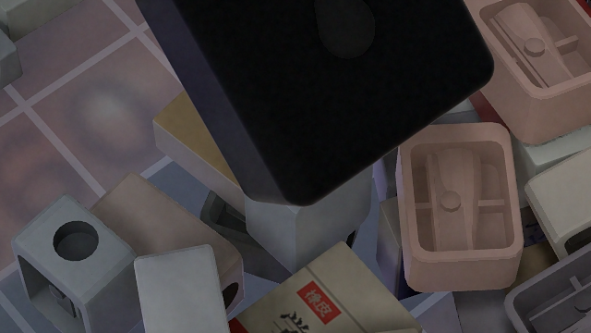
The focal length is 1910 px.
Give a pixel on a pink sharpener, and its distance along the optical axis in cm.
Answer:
(478, 179), 35.0 cm

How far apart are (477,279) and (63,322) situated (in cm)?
8.2

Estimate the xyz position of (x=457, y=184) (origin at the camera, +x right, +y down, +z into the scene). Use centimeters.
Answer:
(2.9, 0.3, 34.7)

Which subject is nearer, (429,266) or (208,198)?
(429,266)

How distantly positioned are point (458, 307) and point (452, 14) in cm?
8.2

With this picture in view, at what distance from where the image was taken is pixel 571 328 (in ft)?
1.12

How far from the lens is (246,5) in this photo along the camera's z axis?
28.3cm

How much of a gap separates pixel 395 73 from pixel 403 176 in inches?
2.17

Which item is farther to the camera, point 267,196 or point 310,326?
point 310,326

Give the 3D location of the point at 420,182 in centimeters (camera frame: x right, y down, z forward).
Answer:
(2.3, 0.3, 35.4)

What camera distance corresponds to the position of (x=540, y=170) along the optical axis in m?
0.35

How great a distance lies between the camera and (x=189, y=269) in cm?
33.1

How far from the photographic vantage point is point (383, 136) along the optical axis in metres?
0.29

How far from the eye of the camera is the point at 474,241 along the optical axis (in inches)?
13.57

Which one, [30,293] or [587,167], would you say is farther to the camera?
[30,293]

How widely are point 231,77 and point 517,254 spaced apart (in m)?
0.08

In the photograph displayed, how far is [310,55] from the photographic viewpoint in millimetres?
287

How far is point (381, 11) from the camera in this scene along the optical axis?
292 millimetres
